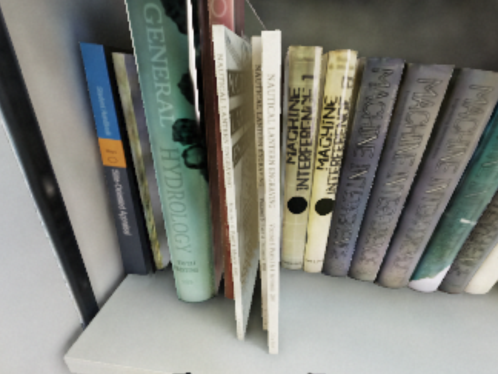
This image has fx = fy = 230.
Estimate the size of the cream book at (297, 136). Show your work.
Real size ≈ 24.9 cm
Edges: (287, 269), (304, 46)
Size in pixels = sqrt((304 - 287)^2 + (269 - 46)^2) = 224 px
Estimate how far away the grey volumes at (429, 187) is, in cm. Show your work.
Real size ≈ 25.1 cm
Edges: (385, 287), (482, 70)
Size in pixels = sqrt((482 - 385)^2 + (287 - 70)^2) = 238 px
Depth = focal length * real size / size in pixels = 230 * 25.1 / 238 = 24.3 cm
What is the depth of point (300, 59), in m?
0.200
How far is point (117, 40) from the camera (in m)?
0.211
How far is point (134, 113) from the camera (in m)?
0.194
